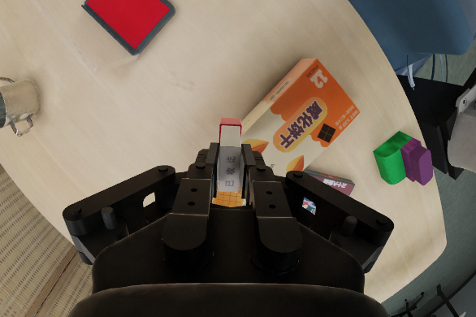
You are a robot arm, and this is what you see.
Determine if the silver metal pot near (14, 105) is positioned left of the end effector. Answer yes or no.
yes
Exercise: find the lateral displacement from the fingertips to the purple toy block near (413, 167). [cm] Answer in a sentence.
It's 27.1 cm right.
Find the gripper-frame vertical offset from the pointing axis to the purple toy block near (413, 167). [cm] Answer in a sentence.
It's 5.9 cm down in the gripper's frame.
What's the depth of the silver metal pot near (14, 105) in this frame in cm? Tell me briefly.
23.1 cm, roughly.
